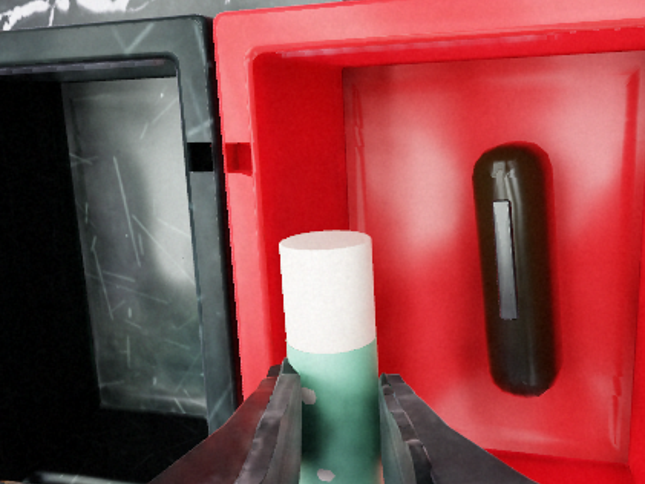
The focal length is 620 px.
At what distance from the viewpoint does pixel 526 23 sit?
0.416ft

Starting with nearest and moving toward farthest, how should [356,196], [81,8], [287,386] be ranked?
[287,386] < [356,196] < [81,8]

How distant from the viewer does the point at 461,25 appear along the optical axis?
5.15 inches

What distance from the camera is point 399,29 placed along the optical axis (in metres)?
0.135

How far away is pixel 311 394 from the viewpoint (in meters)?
0.131

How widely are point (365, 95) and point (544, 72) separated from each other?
0.061 m

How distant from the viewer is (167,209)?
254 millimetres

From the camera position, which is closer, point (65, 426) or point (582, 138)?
point (582, 138)

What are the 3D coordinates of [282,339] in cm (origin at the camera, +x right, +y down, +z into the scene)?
(-1.1, 2.7, 17.1)

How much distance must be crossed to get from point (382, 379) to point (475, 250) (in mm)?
96

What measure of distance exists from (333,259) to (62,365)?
0.186 m

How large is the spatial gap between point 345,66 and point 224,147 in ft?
0.267

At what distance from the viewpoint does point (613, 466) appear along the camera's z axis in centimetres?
22.0

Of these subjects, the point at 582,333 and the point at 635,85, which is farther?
the point at 582,333

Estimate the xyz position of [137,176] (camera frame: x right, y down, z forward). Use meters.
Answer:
(-0.075, -0.027, 0.256)

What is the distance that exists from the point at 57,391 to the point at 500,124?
0.675ft

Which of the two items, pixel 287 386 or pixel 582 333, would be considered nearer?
pixel 287 386

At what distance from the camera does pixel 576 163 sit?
7.93 inches

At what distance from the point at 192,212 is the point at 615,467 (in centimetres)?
17.4

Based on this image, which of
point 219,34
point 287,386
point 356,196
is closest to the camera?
point 287,386

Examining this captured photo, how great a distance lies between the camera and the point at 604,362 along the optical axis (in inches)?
8.40

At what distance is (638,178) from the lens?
198 mm

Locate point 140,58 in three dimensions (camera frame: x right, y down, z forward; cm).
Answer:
(-4.6, -4.6, 15.8)
